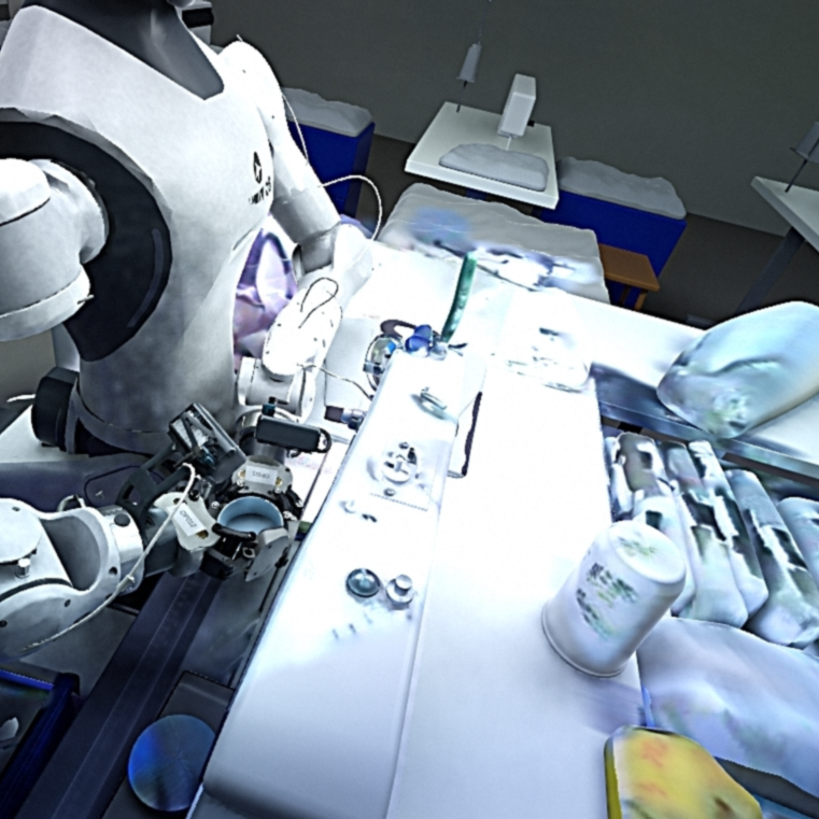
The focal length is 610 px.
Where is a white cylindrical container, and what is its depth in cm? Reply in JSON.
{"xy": [650, 575], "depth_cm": 57.5}
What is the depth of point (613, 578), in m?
0.591
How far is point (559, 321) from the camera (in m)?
1.266
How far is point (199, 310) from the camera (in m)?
0.688
